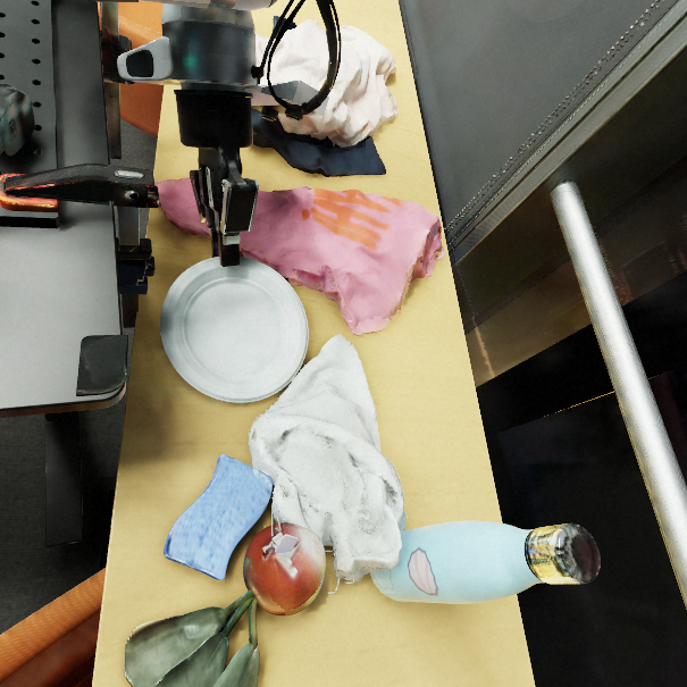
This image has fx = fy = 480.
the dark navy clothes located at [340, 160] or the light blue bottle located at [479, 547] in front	the light blue bottle
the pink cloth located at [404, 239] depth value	680 mm
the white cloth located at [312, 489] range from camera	493 mm
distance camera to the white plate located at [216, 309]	562 mm
